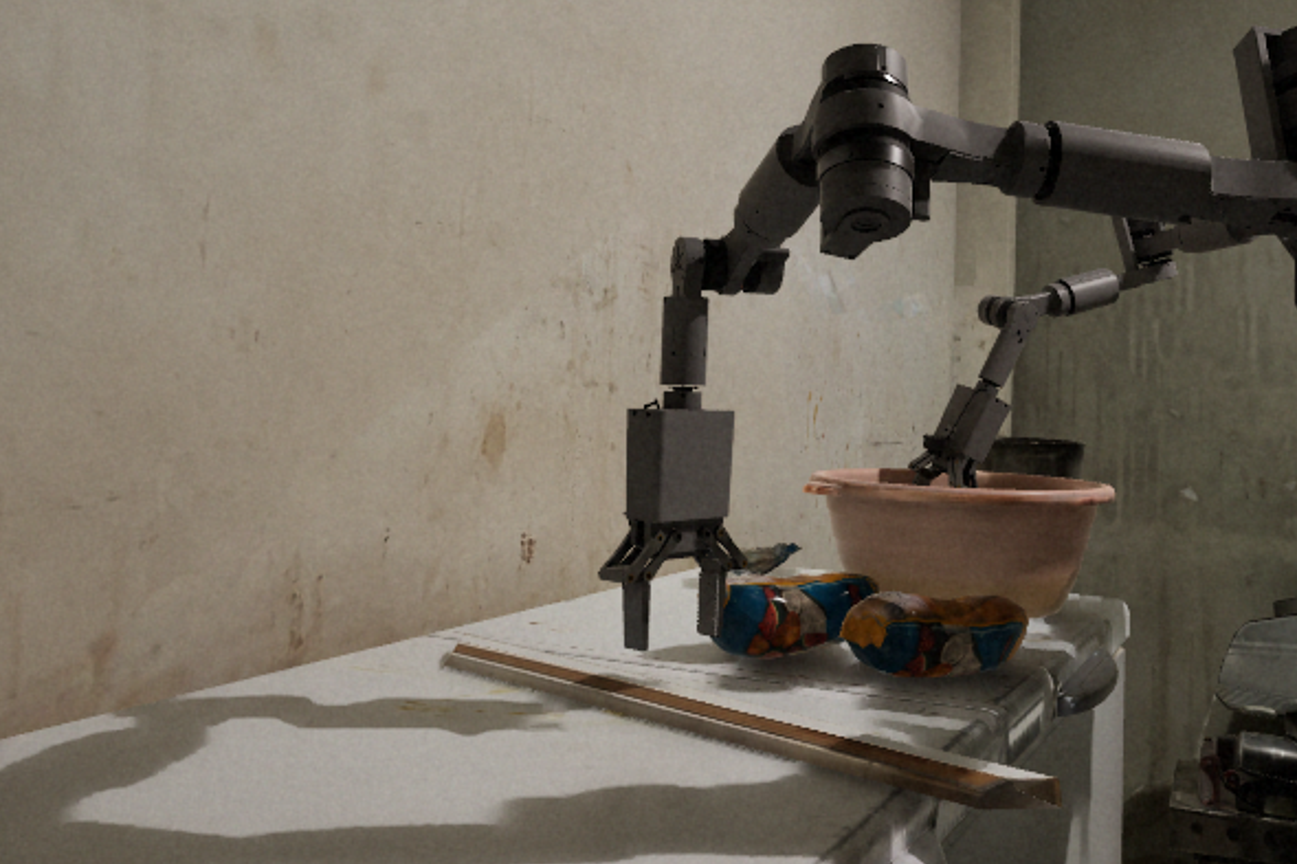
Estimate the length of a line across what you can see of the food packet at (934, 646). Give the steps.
Actual size ≈ 7.6 cm
Endpoints: (934, 598), (934, 677)
Apparent size = 677 - 598 = 79 px
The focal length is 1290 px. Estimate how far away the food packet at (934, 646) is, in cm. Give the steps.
Distance from the camera = focal length · actual size / apparent size = 1290 · 7.6 / 79 = 124.1 cm
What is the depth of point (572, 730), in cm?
104.1
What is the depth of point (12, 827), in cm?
77.8
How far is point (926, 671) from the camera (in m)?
1.278
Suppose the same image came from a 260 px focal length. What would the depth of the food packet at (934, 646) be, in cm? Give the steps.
Distance from the camera = focal length · actual size / apparent size = 260 · 7.6 / 79 = 25.0 cm
